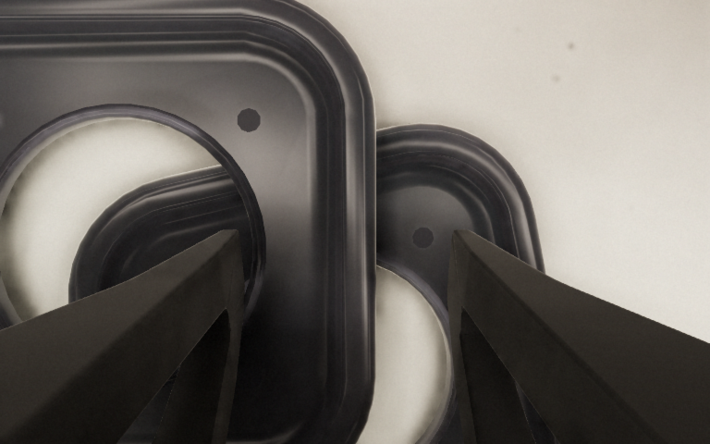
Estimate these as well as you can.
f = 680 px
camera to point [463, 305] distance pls Roughly 10.2 centimetres
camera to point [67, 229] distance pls Roughly 12.9 centimetres
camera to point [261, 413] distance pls Roughly 12.1 centimetres
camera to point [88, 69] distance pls Roughly 11.8 centimetres
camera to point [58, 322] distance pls Roughly 6.6 centimetres
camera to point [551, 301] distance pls Roughly 7.3 centimetres
